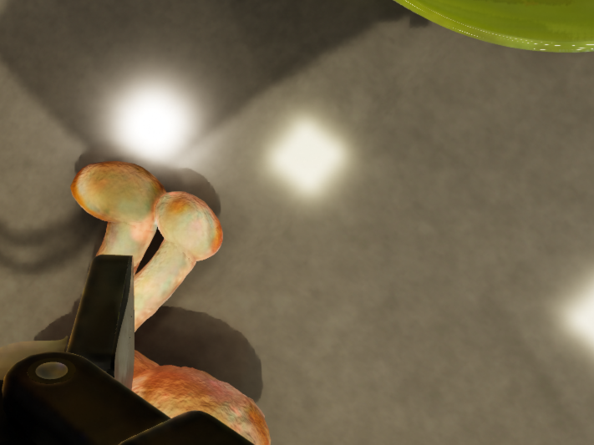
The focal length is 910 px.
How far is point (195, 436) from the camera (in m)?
0.09
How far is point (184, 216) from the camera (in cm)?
32.6
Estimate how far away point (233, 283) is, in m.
0.37
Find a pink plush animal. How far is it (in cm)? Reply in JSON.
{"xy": [127, 199], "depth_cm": 32.9}
